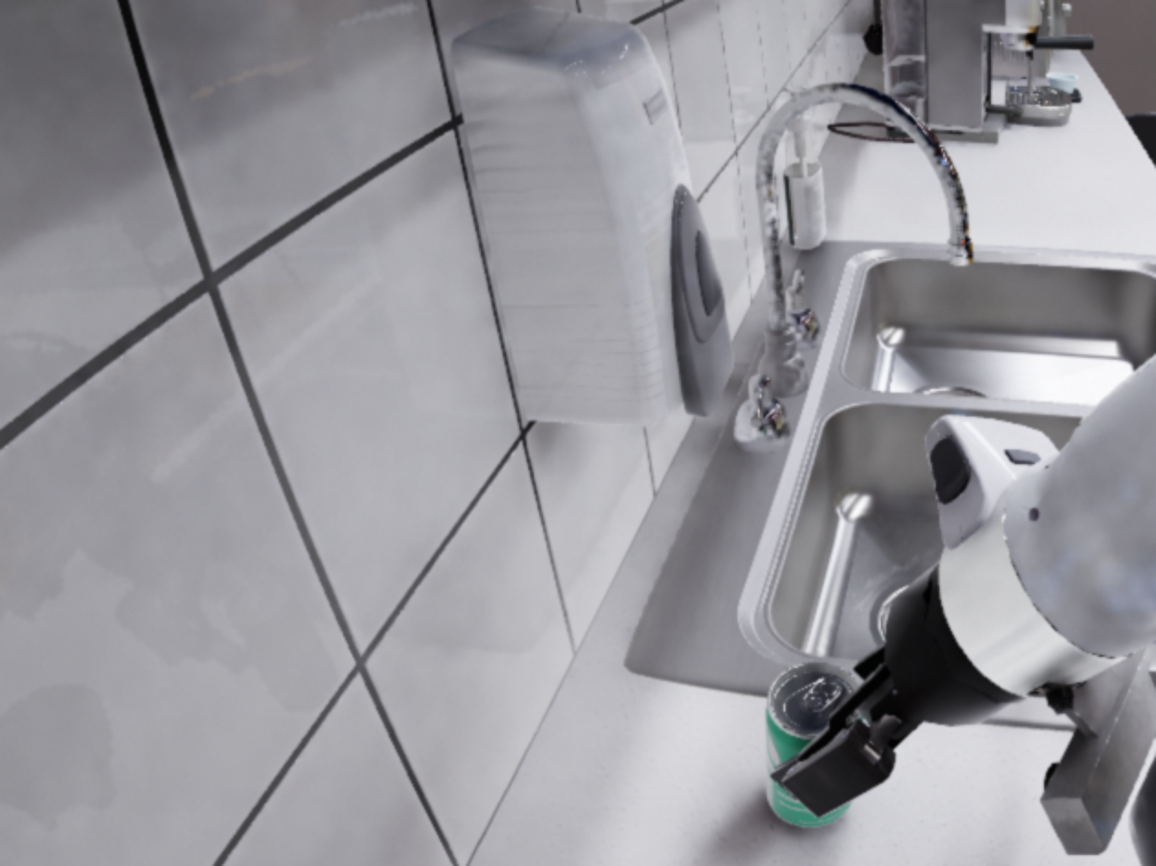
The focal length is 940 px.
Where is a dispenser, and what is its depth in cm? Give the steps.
Location: (690, 301)
Opposite edges: (681, 183), (712, 410)
Apparent size = √((712 − 681)² + (410 − 183)²) = 229 px
True size ≈ 14.2 cm
Distance = focal length × true size ÷ apparent size = 940 × 14.2 ÷ 229 = 58.3 cm
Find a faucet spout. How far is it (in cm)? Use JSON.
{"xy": [925, 140], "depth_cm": 68.9}
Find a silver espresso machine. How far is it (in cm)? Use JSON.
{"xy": [944, 17], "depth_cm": 150.4}
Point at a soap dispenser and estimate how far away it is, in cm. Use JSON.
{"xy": [813, 232], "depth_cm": 124.8}
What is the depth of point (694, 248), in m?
0.540
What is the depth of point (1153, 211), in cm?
123.7
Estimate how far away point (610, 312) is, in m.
0.525
